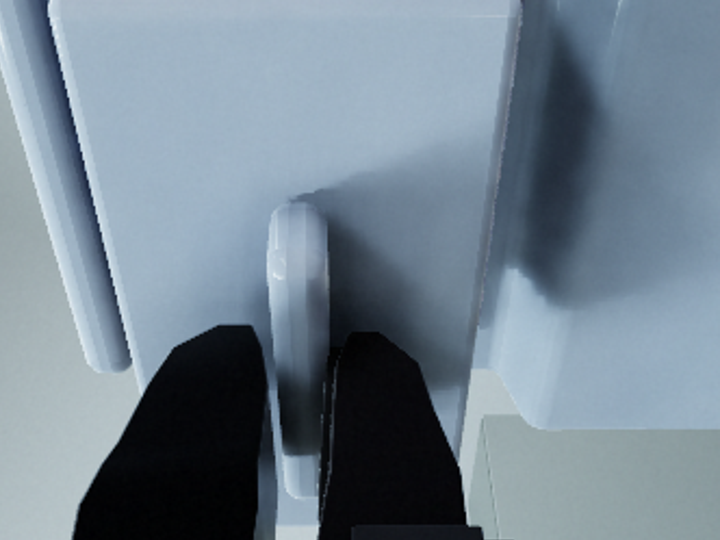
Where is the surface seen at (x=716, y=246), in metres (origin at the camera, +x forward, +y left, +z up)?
(0.169, -0.064, 0.004)

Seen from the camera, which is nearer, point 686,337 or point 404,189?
point 404,189

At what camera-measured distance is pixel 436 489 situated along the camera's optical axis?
10.2 centimetres

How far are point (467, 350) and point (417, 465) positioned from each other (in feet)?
0.104

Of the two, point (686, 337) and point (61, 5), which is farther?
point (686, 337)

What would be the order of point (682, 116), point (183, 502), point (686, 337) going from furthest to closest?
1. point (686, 337)
2. point (682, 116)
3. point (183, 502)

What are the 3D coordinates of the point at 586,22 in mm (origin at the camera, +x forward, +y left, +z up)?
(147, -35, 38)

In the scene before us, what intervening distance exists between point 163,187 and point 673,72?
81 millimetres

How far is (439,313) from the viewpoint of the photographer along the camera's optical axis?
5.01 inches

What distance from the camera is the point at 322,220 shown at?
112 millimetres

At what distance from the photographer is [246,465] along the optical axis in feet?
0.324

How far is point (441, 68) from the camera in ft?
0.332

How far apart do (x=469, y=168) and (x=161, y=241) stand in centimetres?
3.9

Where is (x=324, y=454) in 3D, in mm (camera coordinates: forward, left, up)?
(107, 4, -21)

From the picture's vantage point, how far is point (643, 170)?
157 mm

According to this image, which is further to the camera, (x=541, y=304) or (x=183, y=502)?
(x=541, y=304)

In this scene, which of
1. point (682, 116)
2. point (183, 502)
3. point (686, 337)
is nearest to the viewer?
point (183, 502)

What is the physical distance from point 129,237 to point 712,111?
0.304 ft

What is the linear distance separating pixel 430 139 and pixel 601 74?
51mm

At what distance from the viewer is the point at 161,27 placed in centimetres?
9.7

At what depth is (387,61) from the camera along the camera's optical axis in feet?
0.330

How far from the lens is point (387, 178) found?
0.111 metres
